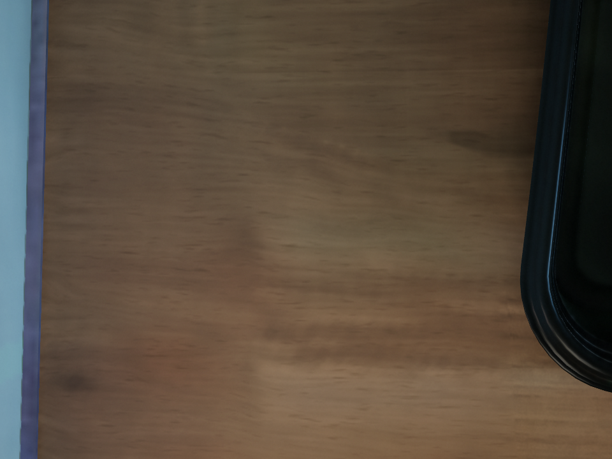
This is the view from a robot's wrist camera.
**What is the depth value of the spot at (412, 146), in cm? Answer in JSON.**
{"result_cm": 23.0}

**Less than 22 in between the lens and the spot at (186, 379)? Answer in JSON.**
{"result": true}

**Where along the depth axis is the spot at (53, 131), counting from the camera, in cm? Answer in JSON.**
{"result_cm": 24.8}

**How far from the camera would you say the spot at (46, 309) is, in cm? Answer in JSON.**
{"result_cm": 24.5}

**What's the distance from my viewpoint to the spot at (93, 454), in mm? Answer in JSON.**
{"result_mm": 240}

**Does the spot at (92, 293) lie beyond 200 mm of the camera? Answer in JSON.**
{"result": true}

